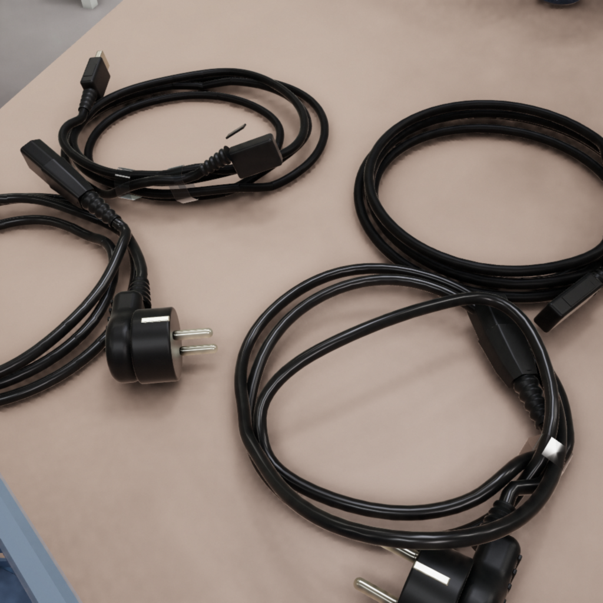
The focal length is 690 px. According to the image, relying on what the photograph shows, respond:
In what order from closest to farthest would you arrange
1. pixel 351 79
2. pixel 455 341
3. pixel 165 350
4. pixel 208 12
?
pixel 165 350
pixel 455 341
pixel 351 79
pixel 208 12

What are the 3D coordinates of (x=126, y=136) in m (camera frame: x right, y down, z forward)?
(-0.123, -0.116, 0.489)

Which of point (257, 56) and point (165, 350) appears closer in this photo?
point (165, 350)

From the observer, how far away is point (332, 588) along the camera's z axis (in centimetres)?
27.8

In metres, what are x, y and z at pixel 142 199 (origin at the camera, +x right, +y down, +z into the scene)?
(-0.101, -0.065, 0.443)

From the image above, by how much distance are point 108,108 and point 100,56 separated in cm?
3.7

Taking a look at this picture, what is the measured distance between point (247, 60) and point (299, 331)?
11.08 inches

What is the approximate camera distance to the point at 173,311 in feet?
1.108

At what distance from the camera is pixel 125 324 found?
327mm

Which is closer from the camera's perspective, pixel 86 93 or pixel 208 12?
pixel 86 93

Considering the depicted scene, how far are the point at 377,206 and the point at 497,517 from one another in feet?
0.634

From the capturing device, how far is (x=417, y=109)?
499 millimetres

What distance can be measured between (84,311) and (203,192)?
109mm

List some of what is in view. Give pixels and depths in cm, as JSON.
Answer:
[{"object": "black coiled cable", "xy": [591, 279], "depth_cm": 35.5}]

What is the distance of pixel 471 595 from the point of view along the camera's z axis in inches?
9.45

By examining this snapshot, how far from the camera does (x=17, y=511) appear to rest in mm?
166

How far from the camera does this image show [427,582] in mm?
242

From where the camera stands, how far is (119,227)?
0.399 meters
